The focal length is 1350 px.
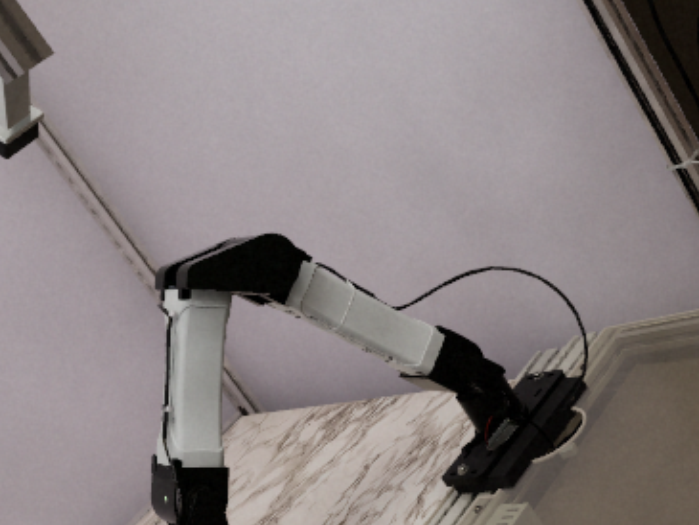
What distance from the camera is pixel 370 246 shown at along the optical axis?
1.897 metres

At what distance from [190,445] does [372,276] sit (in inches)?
24.18

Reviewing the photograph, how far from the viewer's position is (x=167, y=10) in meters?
1.856

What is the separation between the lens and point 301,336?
2126 mm

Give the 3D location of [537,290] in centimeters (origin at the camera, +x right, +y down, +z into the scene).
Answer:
(24.5, 3.6, 175.0)

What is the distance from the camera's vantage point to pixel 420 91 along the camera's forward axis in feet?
5.462

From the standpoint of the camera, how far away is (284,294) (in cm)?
142.5

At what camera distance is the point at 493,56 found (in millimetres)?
1564

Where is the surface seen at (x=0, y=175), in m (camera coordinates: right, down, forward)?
(-0.526, -0.131, 2.134)

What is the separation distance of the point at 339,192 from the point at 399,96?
22.0 cm

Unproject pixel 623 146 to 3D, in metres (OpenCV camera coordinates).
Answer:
(0.312, -0.133, 1.525)

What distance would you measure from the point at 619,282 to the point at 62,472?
0.937m

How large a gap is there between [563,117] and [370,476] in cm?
53.4

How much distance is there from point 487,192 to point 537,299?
167 mm

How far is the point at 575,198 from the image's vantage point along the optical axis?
5.300 feet

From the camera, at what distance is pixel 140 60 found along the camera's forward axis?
1.953 metres

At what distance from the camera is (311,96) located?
1788 millimetres
